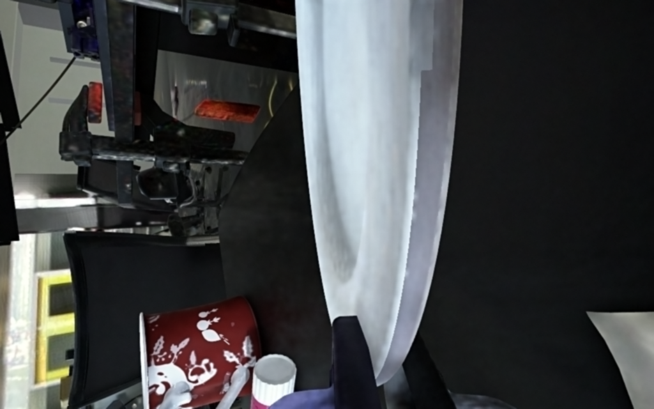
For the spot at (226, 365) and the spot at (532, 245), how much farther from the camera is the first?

0.195 meters.

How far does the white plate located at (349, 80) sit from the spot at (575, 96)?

0.066 meters.

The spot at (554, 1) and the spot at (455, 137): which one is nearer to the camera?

The spot at (554, 1).

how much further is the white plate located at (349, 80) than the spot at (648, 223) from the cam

0.039 meters.

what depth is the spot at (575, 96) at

0.093 meters.

